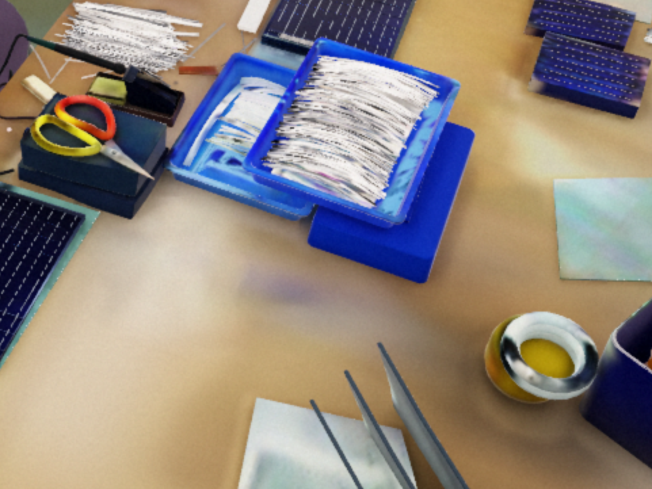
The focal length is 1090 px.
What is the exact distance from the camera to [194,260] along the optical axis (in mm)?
1521

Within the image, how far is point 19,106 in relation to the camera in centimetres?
167.3

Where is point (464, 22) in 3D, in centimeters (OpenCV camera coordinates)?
(24.7, -40.1, 198.3)

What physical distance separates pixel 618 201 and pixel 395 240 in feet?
1.320

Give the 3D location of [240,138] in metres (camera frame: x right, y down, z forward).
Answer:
(-0.132, -0.163, 1.670)

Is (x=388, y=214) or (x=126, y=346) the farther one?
(x=388, y=214)

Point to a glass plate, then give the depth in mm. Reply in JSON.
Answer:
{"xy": [626, 216], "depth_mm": 1706}

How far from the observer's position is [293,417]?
1.362 metres

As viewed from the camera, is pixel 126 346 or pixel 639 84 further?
pixel 639 84

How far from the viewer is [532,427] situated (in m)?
1.429

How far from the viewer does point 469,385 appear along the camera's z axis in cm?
145.6

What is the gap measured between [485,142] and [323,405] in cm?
58.8

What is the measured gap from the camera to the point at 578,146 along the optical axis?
1802 mm

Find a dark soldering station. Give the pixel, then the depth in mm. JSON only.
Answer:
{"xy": [141, 140], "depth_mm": 1534}

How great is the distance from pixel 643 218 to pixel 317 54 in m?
0.556

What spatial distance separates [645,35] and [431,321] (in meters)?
0.829

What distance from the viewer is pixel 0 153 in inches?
62.96

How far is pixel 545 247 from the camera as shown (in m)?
1.642
